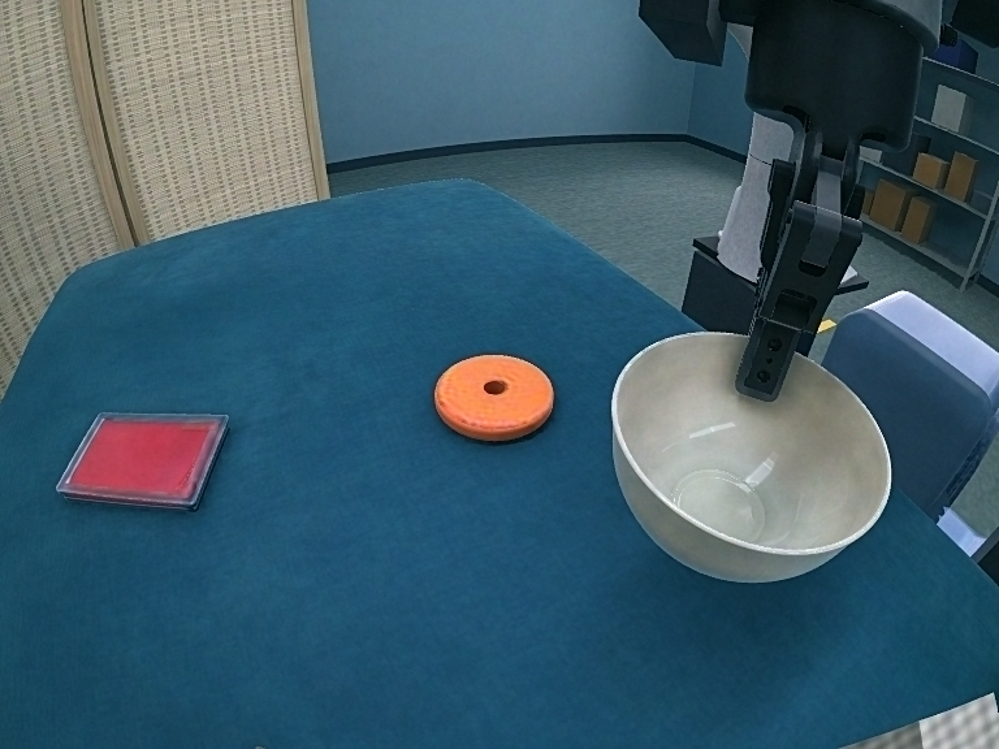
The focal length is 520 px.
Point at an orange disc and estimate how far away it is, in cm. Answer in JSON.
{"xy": [480, 381], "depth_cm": 38.3}
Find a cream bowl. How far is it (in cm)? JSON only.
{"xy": [729, 470], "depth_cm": 23.0}
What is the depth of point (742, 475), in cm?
22.7
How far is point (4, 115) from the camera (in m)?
0.51
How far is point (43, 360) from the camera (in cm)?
41.9
